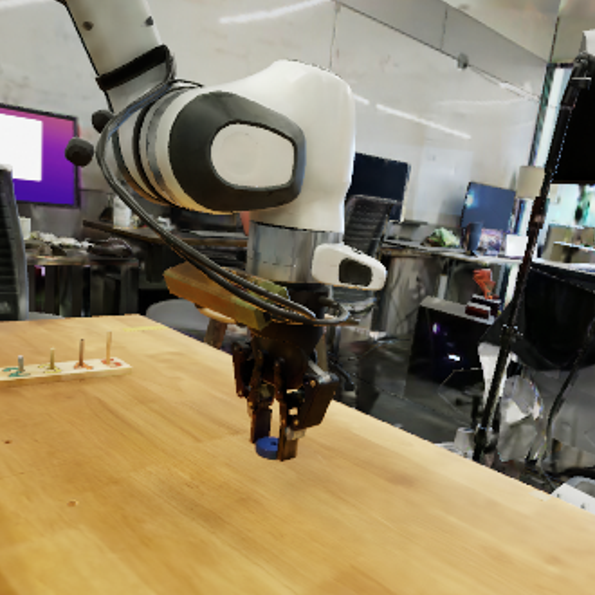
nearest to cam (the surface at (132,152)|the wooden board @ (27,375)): The surface at (132,152).
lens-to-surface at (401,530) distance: 56 centimetres.
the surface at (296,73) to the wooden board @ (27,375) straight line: 57 centimetres.
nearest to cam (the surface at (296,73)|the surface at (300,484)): The surface at (296,73).
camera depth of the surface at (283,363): 58 centimetres.
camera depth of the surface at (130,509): 56 centimetres.
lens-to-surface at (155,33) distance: 56 centimetres.
